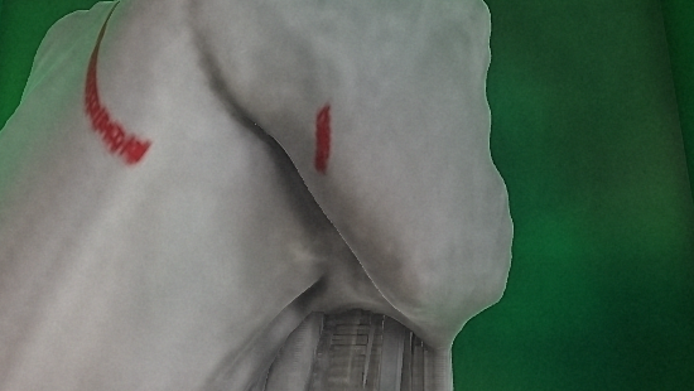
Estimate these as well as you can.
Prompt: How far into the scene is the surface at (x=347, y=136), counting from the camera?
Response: 117 mm

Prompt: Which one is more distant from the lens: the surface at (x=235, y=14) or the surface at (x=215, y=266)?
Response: The surface at (x=235, y=14)

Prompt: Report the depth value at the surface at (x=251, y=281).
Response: 125 mm

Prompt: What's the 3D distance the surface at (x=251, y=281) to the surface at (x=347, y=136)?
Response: 54 mm

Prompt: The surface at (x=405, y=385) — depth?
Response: 124 mm

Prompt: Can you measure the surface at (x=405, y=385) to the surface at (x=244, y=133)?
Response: 99 mm

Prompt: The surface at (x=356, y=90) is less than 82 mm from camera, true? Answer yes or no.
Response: No

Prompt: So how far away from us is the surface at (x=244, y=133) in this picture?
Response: 135 mm

